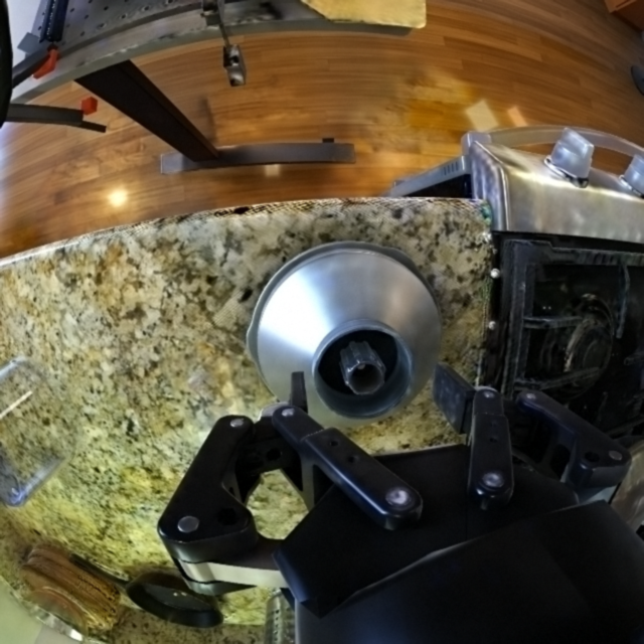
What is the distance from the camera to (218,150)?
92.7 centimetres

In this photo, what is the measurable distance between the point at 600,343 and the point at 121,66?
2.630 ft

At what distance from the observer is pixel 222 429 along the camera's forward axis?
102mm

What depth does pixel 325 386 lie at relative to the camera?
192 millimetres

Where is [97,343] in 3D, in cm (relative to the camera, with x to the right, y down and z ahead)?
(-20.2, 1.9, 24.4)

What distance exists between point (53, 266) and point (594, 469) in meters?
0.372

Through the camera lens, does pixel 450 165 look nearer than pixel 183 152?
Yes

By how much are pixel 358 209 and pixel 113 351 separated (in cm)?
23.9

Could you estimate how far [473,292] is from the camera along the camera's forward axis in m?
0.251

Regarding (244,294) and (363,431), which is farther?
(363,431)

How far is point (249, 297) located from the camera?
24.2 cm

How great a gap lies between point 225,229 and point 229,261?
0.078 feet

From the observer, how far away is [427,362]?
20.4 centimetres

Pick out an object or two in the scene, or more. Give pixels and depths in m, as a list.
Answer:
- grey lid (339, 305): 0.179 m
- stove (510, 313): 0.234 m
- small black frying pan (145, 591): 0.347 m

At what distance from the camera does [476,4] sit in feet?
2.771

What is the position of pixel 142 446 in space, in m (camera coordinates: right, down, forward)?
(-0.179, 0.124, 0.274)

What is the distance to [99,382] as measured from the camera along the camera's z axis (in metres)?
0.254
